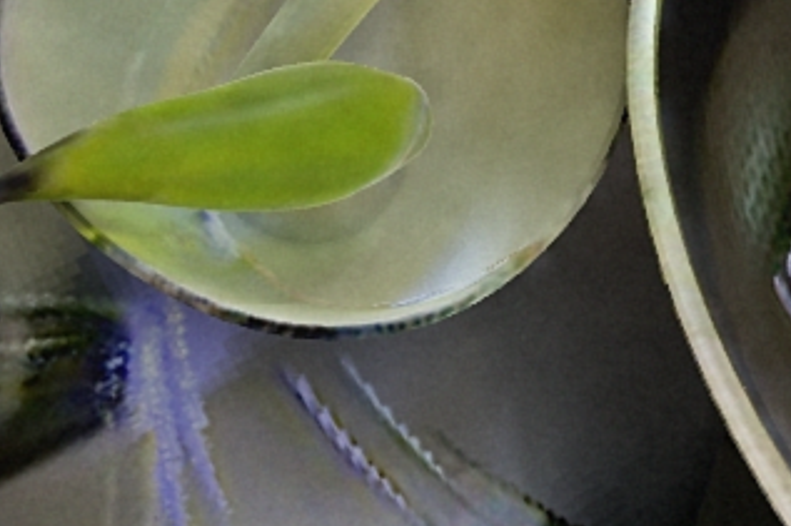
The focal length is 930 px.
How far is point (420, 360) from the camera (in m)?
0.269
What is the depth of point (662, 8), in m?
0.209
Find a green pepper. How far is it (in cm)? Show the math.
Position in the image: (153, 155)
Opposite edges: (193, 92), (217, 211)
Apparent span = sqrt((217 - 193)**2 + (211 - 92)**2) = 121 px
True span ~ 2.6 cm
Depth = focal length * true span / apparent span = 930 * 2.6 / 121 = 20.0 cm
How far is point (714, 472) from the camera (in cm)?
25.5
